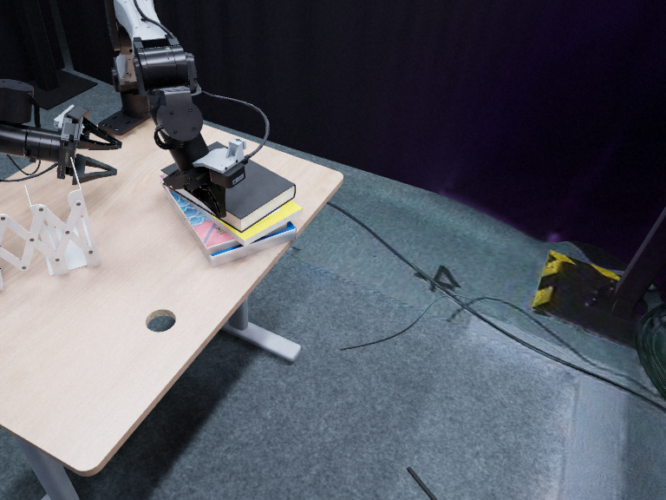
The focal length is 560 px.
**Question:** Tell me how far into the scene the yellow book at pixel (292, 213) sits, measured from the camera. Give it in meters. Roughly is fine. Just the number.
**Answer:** 1.1

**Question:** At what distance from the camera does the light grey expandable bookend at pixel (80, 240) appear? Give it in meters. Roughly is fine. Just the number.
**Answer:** 0.9

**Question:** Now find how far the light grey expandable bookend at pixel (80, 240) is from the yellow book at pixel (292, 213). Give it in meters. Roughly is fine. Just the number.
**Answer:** 0.4

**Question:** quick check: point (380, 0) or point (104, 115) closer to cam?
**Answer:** point (380, 0)

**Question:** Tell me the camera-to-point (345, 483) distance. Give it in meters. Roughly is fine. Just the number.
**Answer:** 1.4

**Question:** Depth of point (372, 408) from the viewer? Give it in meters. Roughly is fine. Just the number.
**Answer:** 1.6

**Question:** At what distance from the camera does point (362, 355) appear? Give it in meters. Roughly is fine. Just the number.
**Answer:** 1.7

